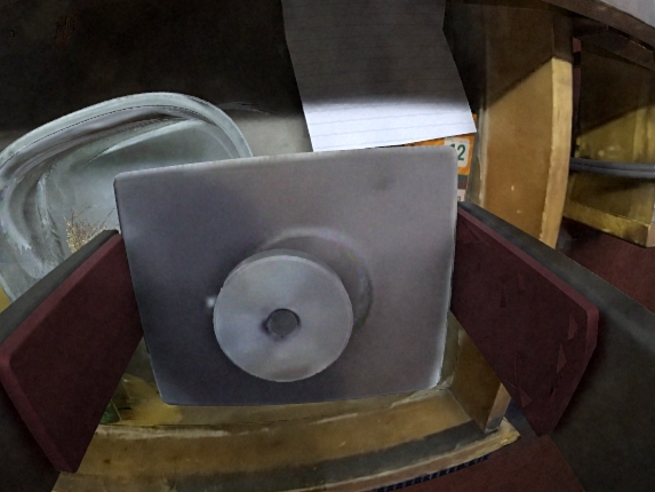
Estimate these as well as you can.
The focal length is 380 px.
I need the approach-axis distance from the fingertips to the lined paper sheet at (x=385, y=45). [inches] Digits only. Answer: 6.0
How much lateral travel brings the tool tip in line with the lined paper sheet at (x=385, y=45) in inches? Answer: right 2.3
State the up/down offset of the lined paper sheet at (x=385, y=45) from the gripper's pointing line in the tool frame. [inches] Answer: up 2.7
